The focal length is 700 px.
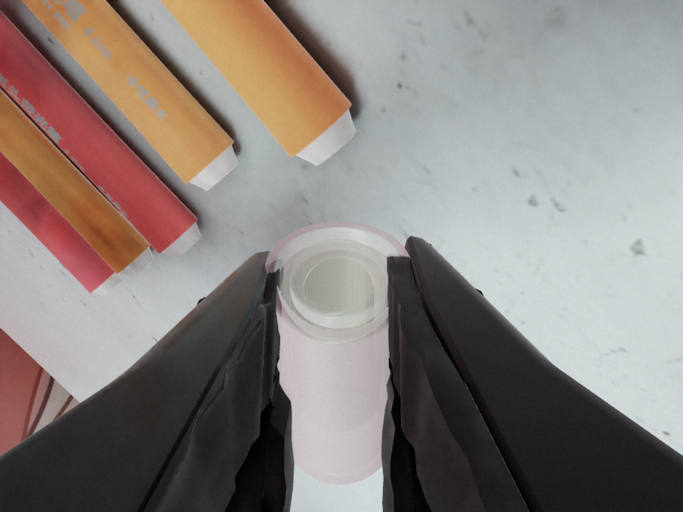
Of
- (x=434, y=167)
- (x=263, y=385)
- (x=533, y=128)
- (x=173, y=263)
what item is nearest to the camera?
(x=263, y=385)

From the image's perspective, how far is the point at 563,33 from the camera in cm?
10.5

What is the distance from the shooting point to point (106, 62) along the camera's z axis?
0.535ft

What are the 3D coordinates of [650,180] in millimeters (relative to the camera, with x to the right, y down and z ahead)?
(50, -12, 113)

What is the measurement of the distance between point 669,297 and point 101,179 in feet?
0.516

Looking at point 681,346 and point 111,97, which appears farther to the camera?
point 111,97

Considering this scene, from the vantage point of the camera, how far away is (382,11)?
12.3 cm

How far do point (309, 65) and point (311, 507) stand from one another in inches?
12.12

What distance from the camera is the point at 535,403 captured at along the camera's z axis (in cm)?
4.0

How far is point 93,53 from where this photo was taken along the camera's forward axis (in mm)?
163

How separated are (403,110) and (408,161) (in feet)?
0.042

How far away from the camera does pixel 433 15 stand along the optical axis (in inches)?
4.59

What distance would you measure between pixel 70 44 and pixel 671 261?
0.138 meters

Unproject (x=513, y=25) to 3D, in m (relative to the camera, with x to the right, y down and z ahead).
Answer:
(0.027, -0.036, 0.109)

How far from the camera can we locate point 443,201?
0.482ft

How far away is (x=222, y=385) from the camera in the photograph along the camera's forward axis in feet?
0.142

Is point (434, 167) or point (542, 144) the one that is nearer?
point (542, 144)

